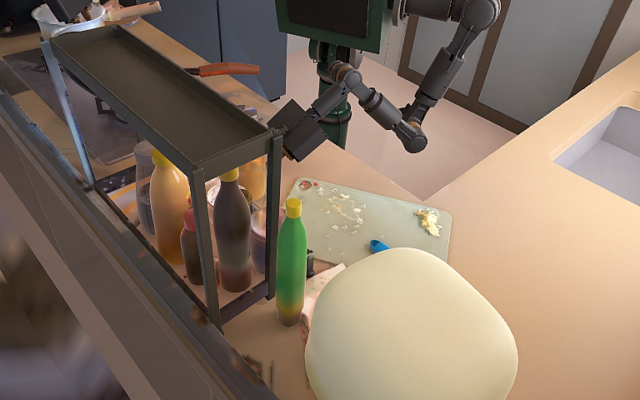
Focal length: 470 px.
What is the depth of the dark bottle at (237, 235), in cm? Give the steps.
Actual span ~ 5.6 cm
Endpoints: (215, 236), (250, 235)
Span in the image = sqrt((250 - 215)**2 + (236 - 235)**2) = 35 px
Distance = focal length * actual span / span in the image = 470 * 5.6 / 35 = 75.2 cm
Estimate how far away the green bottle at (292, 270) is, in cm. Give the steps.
Actual span ~ 4.8 cm
Endpoints: (275, 270), (306, 271)
Span in the image = sqrt((306 - 275)**2 + (271 - 270)**2) = 31 px
Distance = focal length * actual span / span in the image = 470 * 4.8 / 31 = 72.8 cm
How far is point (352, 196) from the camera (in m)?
1.09
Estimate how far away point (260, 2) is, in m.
2.46
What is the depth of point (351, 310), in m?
0.61
